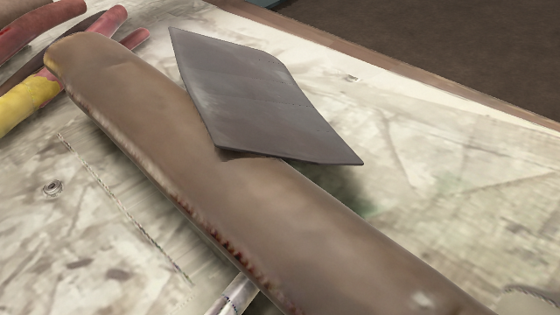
Straight-line distance, the hammer near (x=96, y=72) to the dark grey sheet near (x=270, y=102)?
A. 5.1 in
B. 3.0 in
Answer:
B.
Is it the pliers near (x=12, y=42) or the hammer near (x=96, y=72) that's closer to the camera?
A. the pliers
B. the hammer
Answer:
B.
How much distance separates the camera from the dark grey sheet near (x=270, y=102)?
A. 1.3 in
B. 2.8 in
C. 6.1 in
Answer:
C.
Give me the range from the camera to the spot at pixel (x=245, y=254).
A. 7.0 in
B. 3.7 in
Answer:
B.
At what distance from the camera does the spot at pixel (x=551, y=25) appear?
A. 45.7 in
B. 125.9 in
C. 75.8 in
D. 209.1 in
Answer:
A.
how far apart the spot at pixel (x=245, y=254) and the pliers near (x=12, y=42)
A. 31.3 in
B. 17.3 in
C. 9.5 in
D. 5.2 in
Answer:
C.
Could you estimate how far the spot at pixel (x=220, y=93) is from the camera?
A. 5.8 in
B. 8.4 in
Answer:
A.
